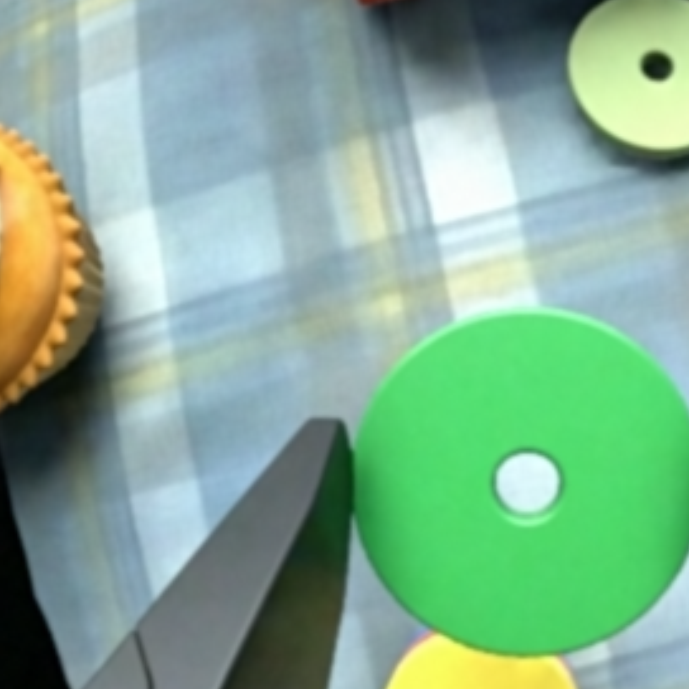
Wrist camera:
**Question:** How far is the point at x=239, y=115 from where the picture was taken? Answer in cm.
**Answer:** 19.8

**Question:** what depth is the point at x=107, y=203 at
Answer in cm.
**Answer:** 20.5

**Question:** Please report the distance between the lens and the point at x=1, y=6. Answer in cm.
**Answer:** 22.3

